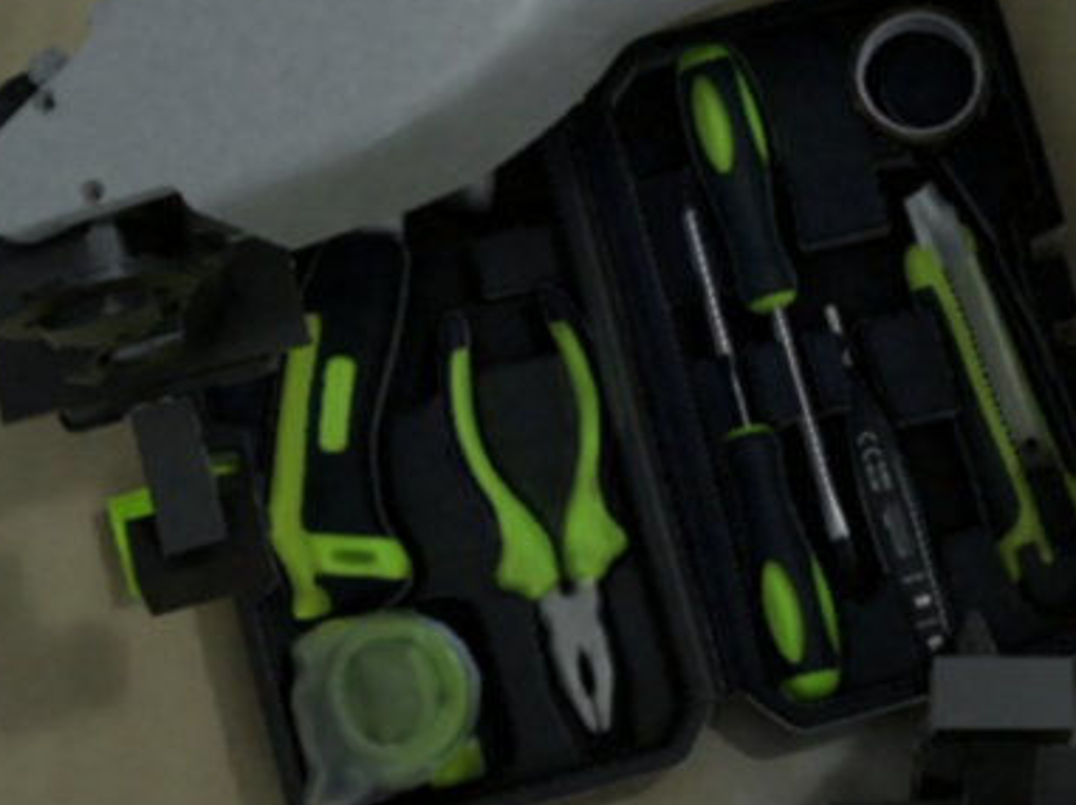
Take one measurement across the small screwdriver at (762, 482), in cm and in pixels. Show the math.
Actual span ≈ 18.6 cm
Opposite edges: (688, 183), (816, 697)
Span in the image = sqrt((816 - 688)^2 + (697 - 183)^2) = 530 px
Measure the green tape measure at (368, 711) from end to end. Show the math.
Actual span ≈ 6.3 cm
Opposite edges: (294, 718), (479, 703)
Span in the image = sqrt((479 - 294)^2 + (718 - 703)^2) = 186 px
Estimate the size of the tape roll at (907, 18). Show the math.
Actual span ≈ 5.3 cm
Opposite edges: (867, 23), (974, 129)
Span in the image = sqrt((974 - 867)^2 + (129 - 23)^2) = 151 px
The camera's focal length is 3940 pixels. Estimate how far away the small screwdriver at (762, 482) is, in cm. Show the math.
Depth = focal length * actual span / span in the image = 3940 * 18.6 / 530 = 138.3 cm
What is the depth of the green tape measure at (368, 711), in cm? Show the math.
Depth = focal length * actual span / span in the image = 3940 * 6.3 / 186 = 133.5 cm
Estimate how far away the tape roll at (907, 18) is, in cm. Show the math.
Depth = focal length * actual span / span in the image = 3940 * 5.3 / 151 = 138.3 cm
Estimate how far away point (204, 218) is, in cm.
117.9
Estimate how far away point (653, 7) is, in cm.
110.7
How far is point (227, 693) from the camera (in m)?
1.37
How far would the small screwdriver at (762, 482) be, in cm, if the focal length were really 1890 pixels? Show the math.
Depth = focal length * actual span / span in the image = 1890 * 18.6 / 530 = 66.3 cm
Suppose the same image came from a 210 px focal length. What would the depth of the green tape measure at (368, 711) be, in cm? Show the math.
Depth = focal length * actual span / span in the image = 210 * 6.3 / 186 = 7.1 cm
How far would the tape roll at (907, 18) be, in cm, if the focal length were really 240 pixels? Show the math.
Depth = focal length * actual span / span in the image = 240 * 5.3 / 151 = 8.4 cm
